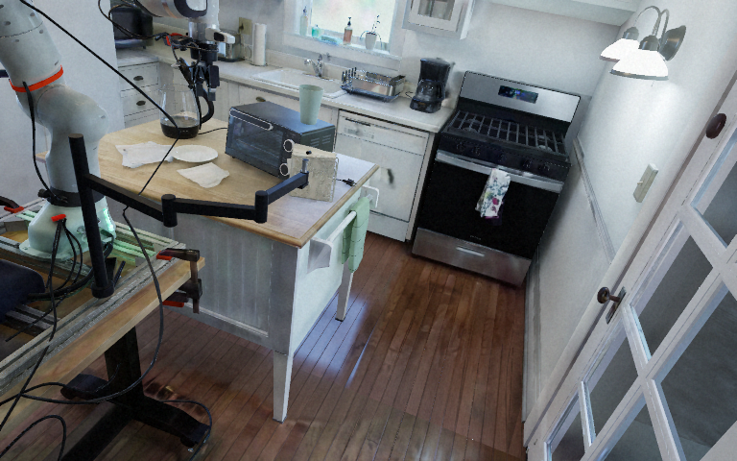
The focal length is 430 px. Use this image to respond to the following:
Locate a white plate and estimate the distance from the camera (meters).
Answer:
[198, 150], 1.739 meters

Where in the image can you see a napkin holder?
[320,162]

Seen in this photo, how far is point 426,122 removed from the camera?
2.685m

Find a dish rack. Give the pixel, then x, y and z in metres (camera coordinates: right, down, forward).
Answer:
(368, 85), at (0.003, -0.976, 2.915)

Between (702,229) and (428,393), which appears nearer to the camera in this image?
(702,229)

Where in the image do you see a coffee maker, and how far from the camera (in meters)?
[433,67], 2.799 meters

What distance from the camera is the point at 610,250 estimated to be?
1.586 metres

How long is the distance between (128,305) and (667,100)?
181.6 cm

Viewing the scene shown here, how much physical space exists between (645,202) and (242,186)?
1.352 metres

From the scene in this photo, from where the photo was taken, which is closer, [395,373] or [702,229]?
[702,229]

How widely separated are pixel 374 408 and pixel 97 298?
1.287 meters

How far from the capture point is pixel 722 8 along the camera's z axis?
4.296 ft

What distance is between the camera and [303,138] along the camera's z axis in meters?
1.521

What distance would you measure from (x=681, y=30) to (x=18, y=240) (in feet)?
7.382

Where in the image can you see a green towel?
(357, 237)

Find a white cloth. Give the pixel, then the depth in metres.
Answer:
[130,154], 1.598 metres

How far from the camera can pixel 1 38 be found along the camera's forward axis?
2.810 feet

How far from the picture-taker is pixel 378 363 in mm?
2136

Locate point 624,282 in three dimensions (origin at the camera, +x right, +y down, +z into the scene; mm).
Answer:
(820, 168, 1383)

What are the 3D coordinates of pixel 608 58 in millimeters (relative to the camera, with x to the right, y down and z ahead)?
(997, -714, 1789)

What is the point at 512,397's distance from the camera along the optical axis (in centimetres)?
209.4

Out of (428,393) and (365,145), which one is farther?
(365,145)

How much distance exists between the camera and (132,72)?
291.6cm
